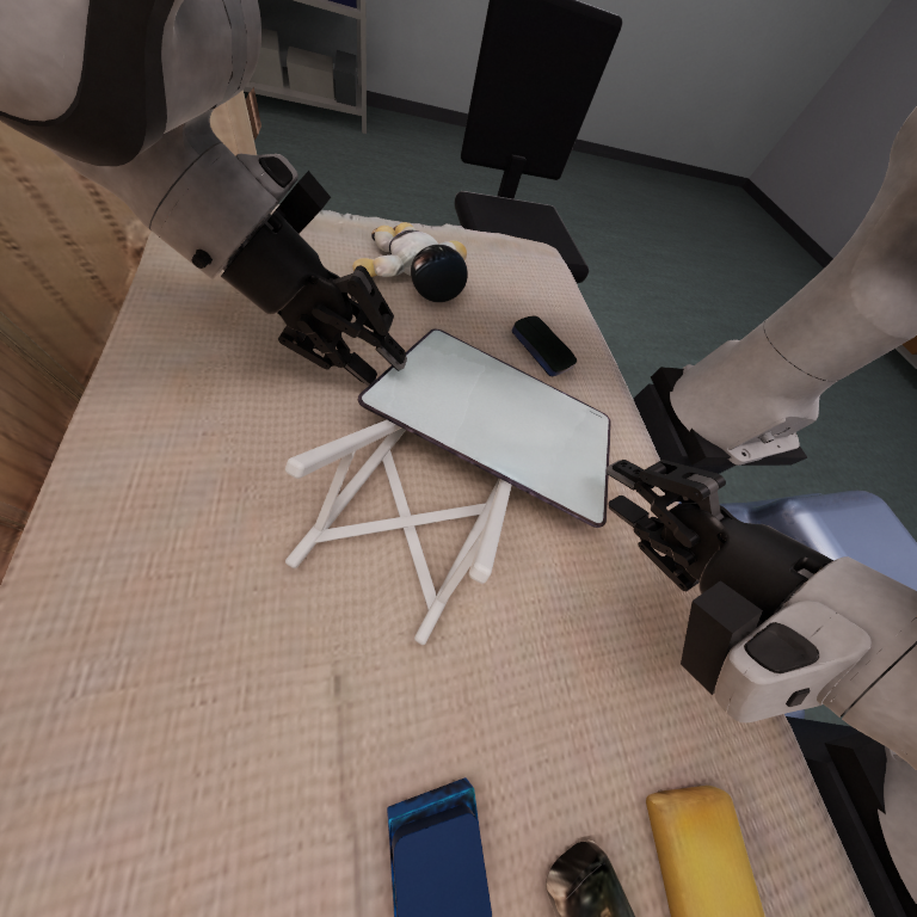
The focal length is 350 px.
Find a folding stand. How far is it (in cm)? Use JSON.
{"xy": [485, 542], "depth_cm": 24.5}
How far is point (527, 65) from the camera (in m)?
1.125
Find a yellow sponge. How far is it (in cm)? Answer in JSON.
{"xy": [696, 814], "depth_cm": 29.0}
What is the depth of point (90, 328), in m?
0.664
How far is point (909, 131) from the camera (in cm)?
32.2
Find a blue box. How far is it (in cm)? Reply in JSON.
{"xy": [444, 831], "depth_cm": 23.8}
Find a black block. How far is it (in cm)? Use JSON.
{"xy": [552, 349], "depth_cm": 53.9}
